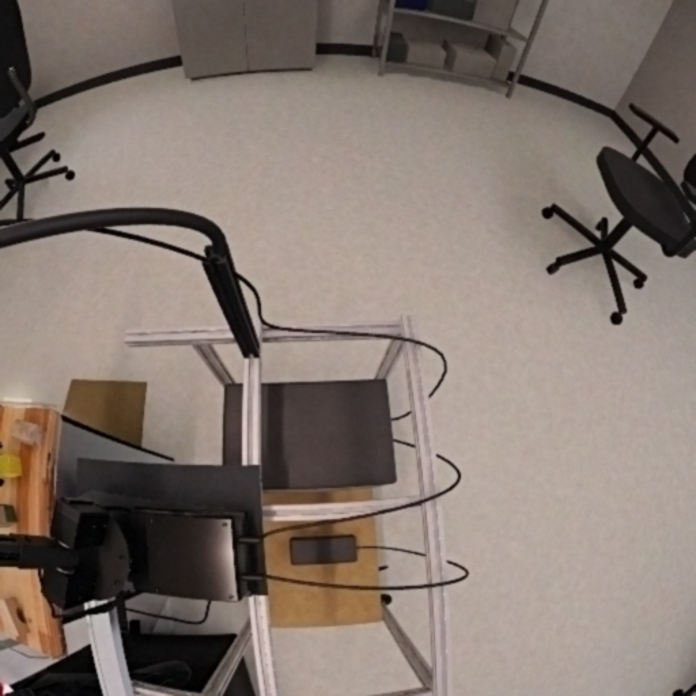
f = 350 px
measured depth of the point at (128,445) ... 25.1 inches
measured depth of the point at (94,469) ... 13.5 inches
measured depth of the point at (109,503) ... 12.9 inches
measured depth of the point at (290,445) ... 19.1 inches
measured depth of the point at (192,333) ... 18.5 inches
